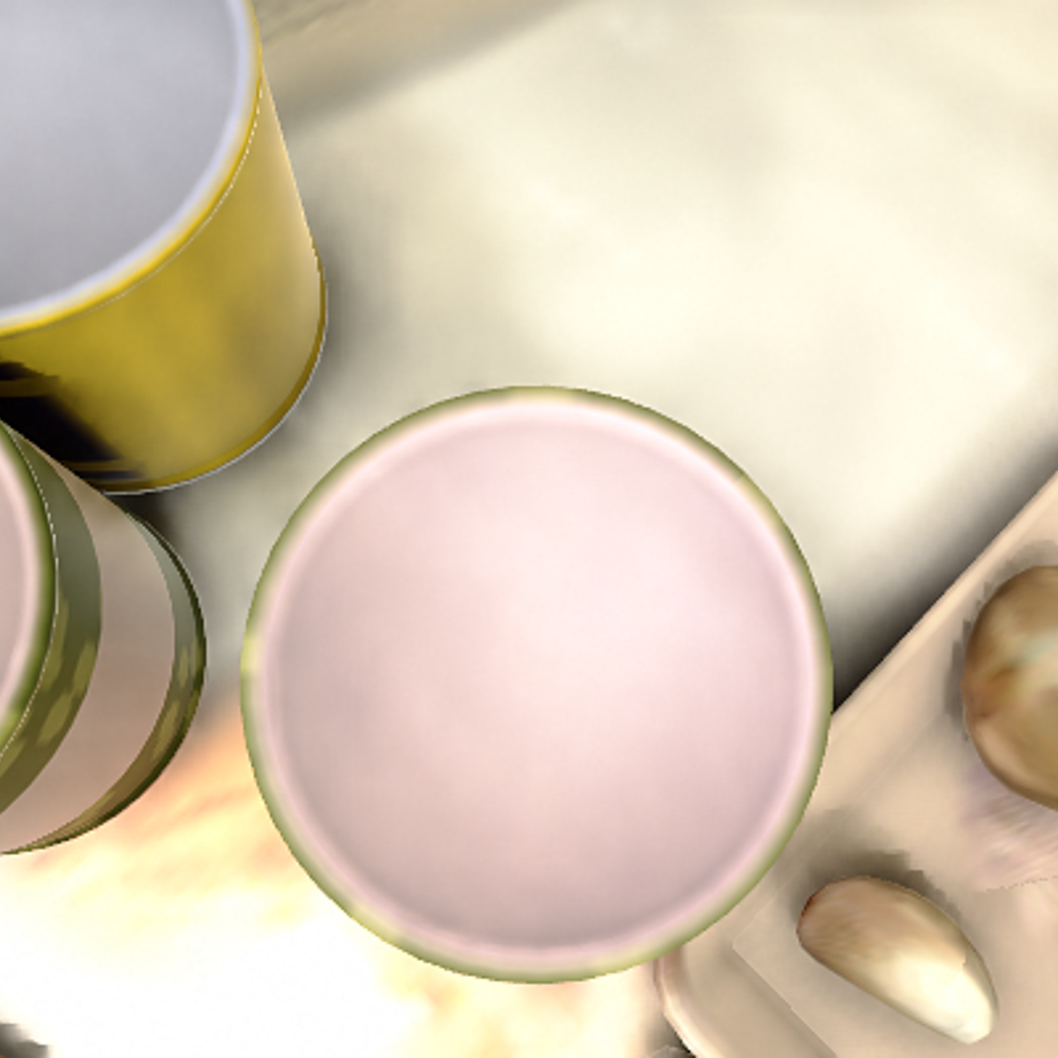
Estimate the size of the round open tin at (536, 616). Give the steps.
Physical size ~ 6.3 cm
Endpoints: (536, 386), (536, 983)
Size in pixels = 983 - 386 = 597 px
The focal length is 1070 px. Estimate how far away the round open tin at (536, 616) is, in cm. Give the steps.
Distance = focal length * physical size / size in pixels = 1070 * 6.3 / 597 = 11.3 cm
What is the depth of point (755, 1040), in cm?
19.2
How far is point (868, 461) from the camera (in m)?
0.231
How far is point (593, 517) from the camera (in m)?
0.121
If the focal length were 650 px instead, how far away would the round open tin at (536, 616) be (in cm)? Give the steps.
Distance = focal length * physical size / size in pixels = 650 * 6.3 / 597 = 6.9 cm
